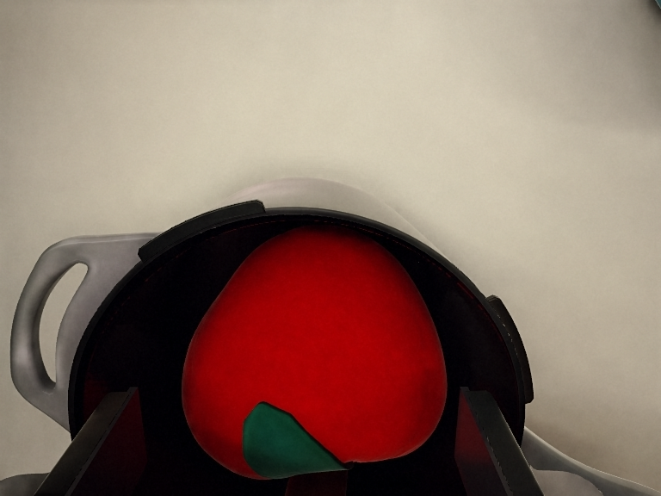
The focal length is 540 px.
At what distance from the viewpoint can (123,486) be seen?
0.12m

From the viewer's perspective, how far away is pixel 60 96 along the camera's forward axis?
0.21 m

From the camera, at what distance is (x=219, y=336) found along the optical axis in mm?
150

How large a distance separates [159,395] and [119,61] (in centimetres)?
12.4

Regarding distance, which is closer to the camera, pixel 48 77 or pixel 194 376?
pixel 194 376

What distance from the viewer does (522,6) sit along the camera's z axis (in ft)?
0.60

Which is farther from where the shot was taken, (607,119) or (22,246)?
(22,246)

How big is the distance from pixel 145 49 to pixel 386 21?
0.09 metres

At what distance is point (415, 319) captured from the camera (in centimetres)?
15.3

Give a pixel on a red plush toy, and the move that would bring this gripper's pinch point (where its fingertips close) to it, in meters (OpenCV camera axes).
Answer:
[286, 381], offset (-0.004, -0.007, -0.007)

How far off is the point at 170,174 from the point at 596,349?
180 millimetres

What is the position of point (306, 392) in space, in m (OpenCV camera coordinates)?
(-0.006, 0.036, 0.136)

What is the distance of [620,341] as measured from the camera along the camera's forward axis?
0.685 feet

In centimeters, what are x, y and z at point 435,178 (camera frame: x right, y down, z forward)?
(3.9, -2.6, 20.1)

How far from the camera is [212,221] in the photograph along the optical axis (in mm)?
121

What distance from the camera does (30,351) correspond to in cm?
13.6

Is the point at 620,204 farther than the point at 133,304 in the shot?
Yes
